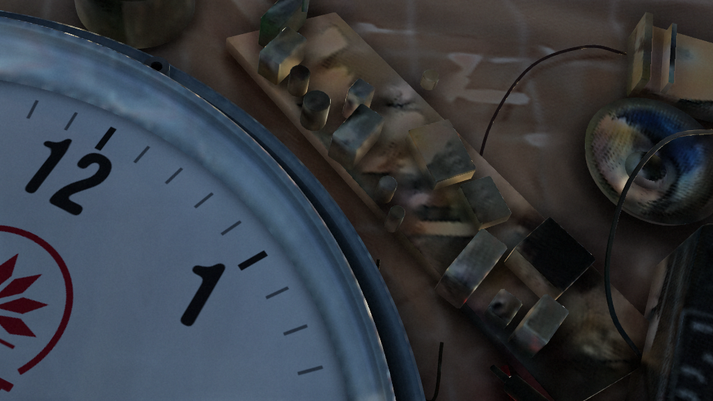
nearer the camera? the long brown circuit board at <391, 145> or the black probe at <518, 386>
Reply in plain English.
Weighing the long brown circuit board at <391, 145> against the black probe at <518, 386> for camera distance, the nearer is the black probe.

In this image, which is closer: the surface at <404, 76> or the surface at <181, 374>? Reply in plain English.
Depth-wise, of the surface at <404, 76> and the surface at <181, 374>, the nearer is the surface at <181, 374>.

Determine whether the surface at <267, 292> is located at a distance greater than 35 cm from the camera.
No

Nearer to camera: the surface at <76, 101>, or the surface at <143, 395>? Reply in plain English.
Between the surface at <76, 101> and the surface at <143, 395>, the one closer to the camera is the surface at <143, 395>.

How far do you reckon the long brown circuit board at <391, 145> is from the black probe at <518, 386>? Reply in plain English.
The distance from the long brown circuit board at <391, 145> to the black probe at <518, 386> is 9.2 cm.

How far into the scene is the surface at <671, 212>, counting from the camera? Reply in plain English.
The depth of the surface at <671, 212> is 27.8 cm.

